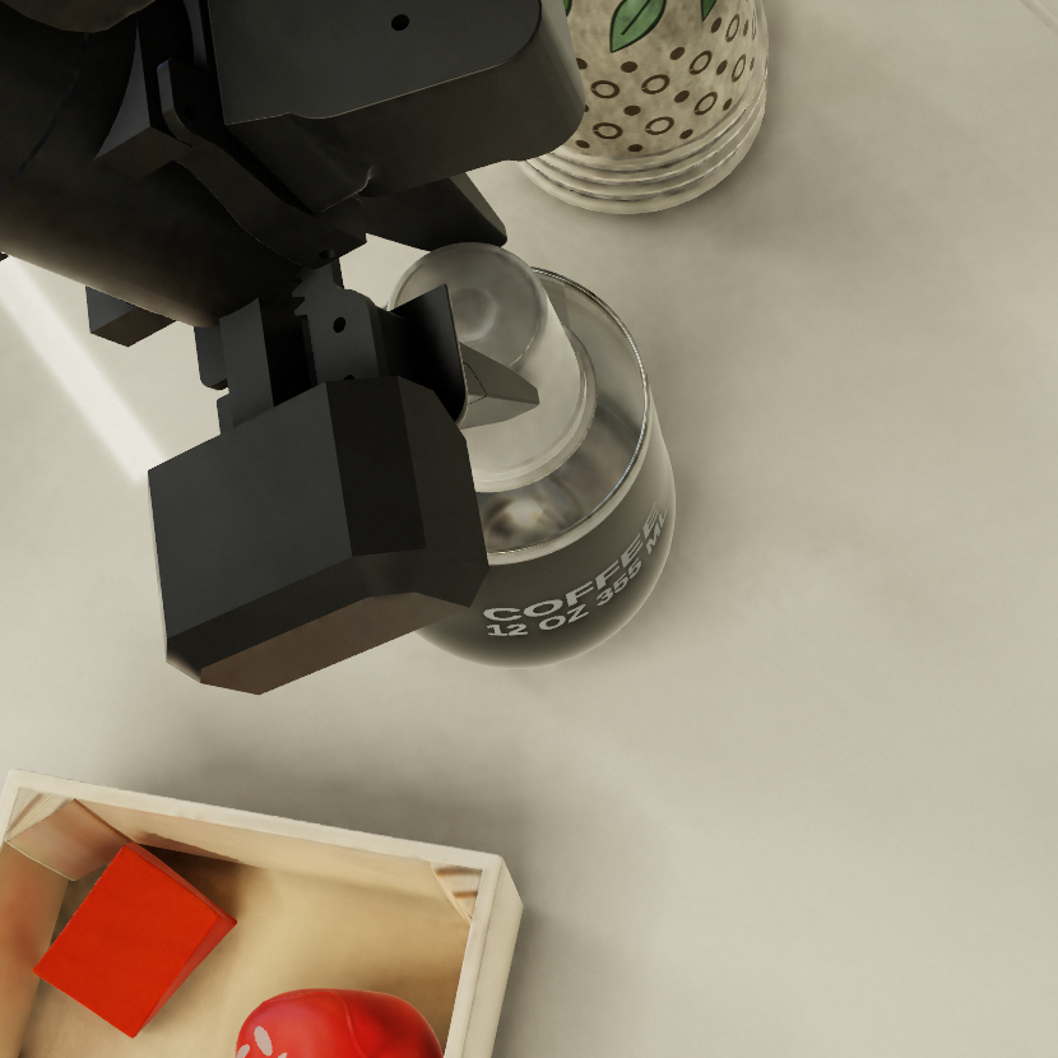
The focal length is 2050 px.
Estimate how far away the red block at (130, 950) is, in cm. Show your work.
Physical size: about 4.1 cm
Edges: (88, 1009), (183, 879)
Apparent size = sqrt((183 - 88)^2 + (1009 - 879)^2) = 161 px
Distance from the camera = focal length * physical size / apparent size = 2050 * 4.1 / 161 = 52.2 cm
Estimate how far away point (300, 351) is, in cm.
38.7
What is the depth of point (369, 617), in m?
0.359
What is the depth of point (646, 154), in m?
0.626
